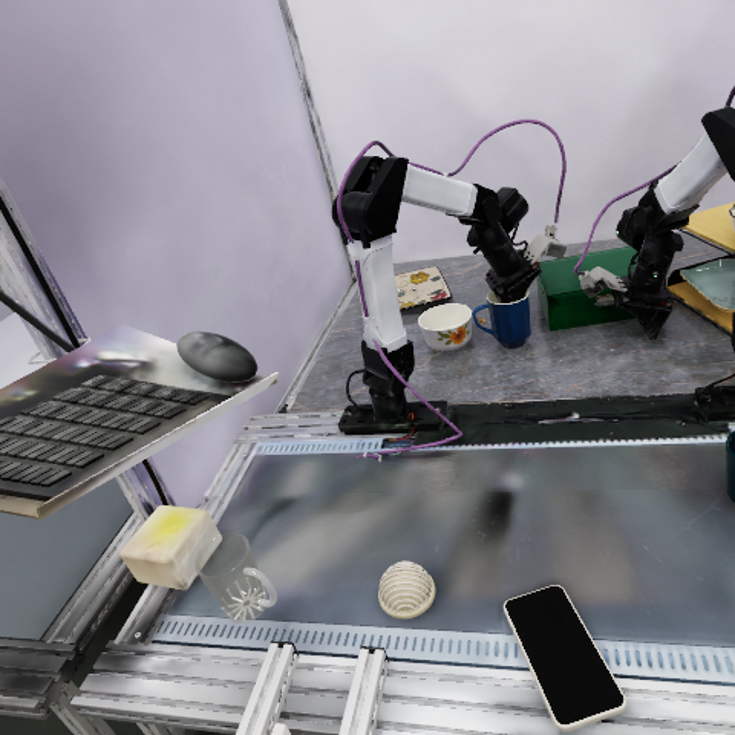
Along whichever side is longest, how long is the phone at (561, 671)? Measure in metres. Leave out the unit.
0.159
Is the phone at (561, 671) more than 0.2m in width? Answer yes or no.
No.
What's the camera depth reading for the floral tray at (426, 287)? Measure in metres. Leave out the unit.
1.597
What distance is the keyboard at (42, 466) from the camera at? Measure in metres. Leave out the unit.
0.562
So how far away from us is the computer mouse at (196, 348) in this picture? Measure in metres. Leave out the unit.
0.698
